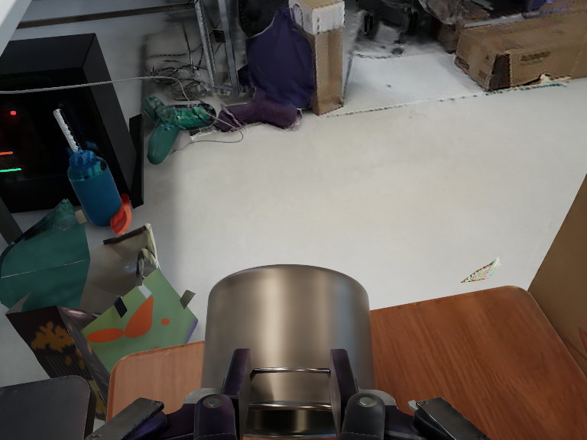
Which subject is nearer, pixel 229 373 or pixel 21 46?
pixel 229 373

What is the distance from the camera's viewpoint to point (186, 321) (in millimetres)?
1232

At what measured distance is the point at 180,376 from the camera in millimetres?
367

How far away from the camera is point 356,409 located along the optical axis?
14.8 cm

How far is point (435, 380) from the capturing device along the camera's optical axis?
0.357m

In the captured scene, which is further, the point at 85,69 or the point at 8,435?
the point at 85,69

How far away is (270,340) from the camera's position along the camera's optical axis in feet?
0.708

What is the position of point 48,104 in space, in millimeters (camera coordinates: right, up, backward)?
(-714, 338, -1413)

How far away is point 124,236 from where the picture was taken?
0.974 meters

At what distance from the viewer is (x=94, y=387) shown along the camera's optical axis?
1.037m

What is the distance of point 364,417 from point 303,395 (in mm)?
63

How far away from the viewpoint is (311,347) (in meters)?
0.215

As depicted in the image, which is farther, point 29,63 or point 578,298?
point 29,63

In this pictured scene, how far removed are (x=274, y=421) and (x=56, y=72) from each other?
1.356 metres

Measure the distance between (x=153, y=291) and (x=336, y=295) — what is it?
822mm

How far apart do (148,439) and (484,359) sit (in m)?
0.296

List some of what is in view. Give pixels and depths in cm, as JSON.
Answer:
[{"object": "blue cylinder", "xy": [101, 199], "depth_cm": 153.2}]

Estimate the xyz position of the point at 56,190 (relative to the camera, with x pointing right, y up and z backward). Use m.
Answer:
(-0.798, 0.099, -1.635)
